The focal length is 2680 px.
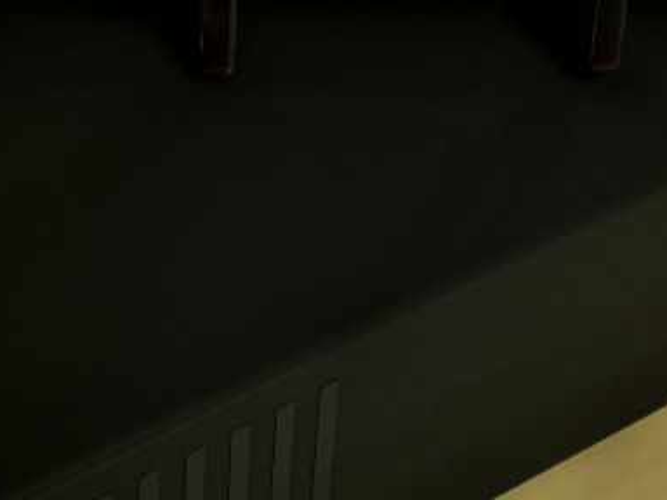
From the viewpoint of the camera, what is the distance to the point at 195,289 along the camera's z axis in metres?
0.595

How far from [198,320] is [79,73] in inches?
3.51

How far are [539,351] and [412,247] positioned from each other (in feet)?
0.167

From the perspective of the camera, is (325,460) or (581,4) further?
(581,4)

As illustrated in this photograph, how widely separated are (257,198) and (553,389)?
0.093 m

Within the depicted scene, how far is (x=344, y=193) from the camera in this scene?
0.621 m

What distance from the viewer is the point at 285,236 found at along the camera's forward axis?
60.9 centimetres

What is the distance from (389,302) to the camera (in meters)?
0.596

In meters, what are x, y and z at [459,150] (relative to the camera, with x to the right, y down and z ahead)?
(0.030, -0.024, 0.635)

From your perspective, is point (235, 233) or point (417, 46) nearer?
point (235, 233)

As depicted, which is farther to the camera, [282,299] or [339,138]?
[339,138]

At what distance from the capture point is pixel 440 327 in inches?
23.91

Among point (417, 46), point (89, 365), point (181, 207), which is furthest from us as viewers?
point (417, 46)

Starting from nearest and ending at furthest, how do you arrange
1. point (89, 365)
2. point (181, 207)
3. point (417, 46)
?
point (89, 365)
point (181, 207)
point (417, 46)

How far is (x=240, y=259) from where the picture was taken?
0.603 m

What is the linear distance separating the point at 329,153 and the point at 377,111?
20 millimetres

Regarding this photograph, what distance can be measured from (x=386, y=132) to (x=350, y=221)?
33 millimetres

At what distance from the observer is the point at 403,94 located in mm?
649

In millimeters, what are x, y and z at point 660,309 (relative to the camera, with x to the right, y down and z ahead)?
(81, 15, 665)

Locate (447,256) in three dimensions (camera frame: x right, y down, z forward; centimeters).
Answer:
(2.6, 0.1, 60.8)

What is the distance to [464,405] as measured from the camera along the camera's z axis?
24.96 inches

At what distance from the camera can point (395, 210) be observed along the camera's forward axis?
618mm

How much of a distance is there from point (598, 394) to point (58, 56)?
15.9 centimetres
